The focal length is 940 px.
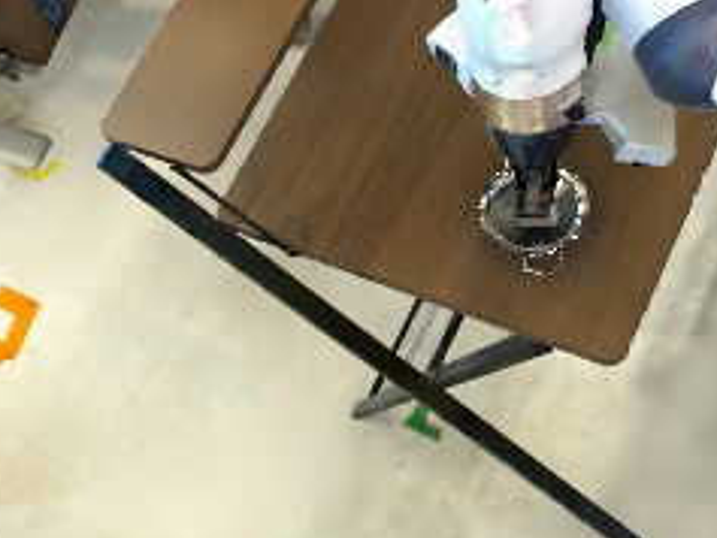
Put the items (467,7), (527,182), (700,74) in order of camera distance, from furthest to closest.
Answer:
(527,182) > (467,7) > (700,74)

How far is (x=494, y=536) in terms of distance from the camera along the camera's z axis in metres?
1.519

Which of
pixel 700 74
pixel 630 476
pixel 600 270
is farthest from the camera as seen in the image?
pixel 630 476

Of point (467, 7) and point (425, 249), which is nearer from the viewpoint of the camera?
point (467, 7)

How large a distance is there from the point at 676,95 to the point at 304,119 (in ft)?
1.701

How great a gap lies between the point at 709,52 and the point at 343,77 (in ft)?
1.798

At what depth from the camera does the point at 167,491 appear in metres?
1.646

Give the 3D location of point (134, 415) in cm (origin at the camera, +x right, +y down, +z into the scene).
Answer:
(-42.0, 27.6, 172.1)

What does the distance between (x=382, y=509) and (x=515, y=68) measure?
105.3 cm

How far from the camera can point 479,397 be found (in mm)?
1621

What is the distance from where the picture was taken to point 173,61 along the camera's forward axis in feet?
3.190

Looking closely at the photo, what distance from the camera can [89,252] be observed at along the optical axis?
1.896 m

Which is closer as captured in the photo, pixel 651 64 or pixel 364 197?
pixel 651 64

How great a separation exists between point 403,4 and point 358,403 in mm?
756

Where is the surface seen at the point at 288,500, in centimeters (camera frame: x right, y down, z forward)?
(-12.0, 39.9, 160.1)

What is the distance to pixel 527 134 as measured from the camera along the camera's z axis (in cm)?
74.8

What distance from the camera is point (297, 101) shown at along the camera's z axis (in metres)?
1.076

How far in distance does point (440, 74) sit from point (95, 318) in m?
1.033

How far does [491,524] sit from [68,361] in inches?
33.80

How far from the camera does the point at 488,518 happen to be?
60.35 inches

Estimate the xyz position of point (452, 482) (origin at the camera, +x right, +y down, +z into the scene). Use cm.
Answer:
(15.2, 35.3, 156.8)

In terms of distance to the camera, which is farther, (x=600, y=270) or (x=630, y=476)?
(x=630, y=476)

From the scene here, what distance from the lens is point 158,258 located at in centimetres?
185.8
